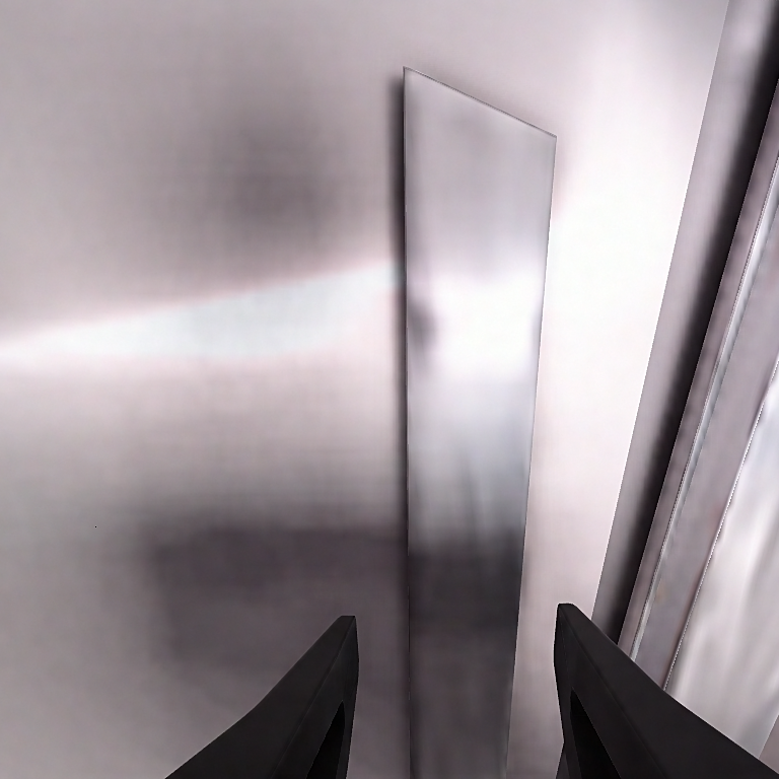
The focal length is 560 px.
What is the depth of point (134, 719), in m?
0.144
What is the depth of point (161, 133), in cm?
9.6
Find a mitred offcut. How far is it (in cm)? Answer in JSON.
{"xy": [470, 481], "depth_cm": 10.6}
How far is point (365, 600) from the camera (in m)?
0.130
